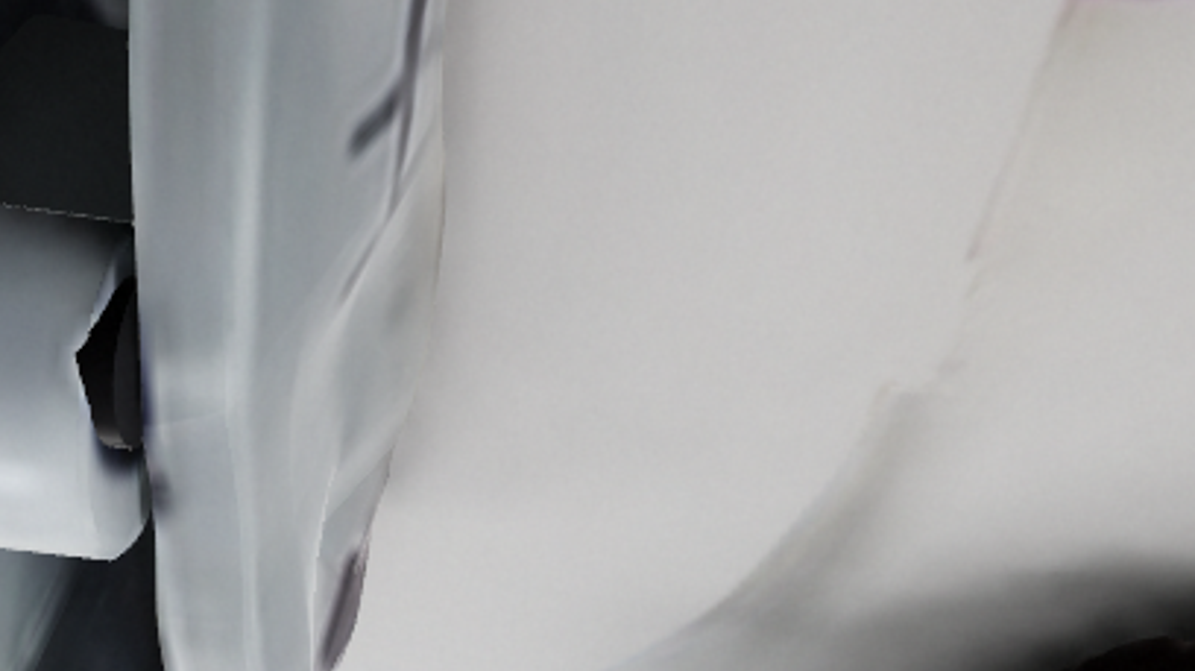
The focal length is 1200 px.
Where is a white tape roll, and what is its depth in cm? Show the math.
Location: (16, 323)
Edge pixels: (8, 205), (8, 547)
Size in pixels = 547 - 205 = 342 px
True size ≈ 4.1 cm
Depth = focal length · true size / size in pixels = 1200 · 4.1 / 342 = 14.4 cm
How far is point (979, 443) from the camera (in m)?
0.267
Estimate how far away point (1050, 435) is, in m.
0.264
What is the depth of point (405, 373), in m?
0.237
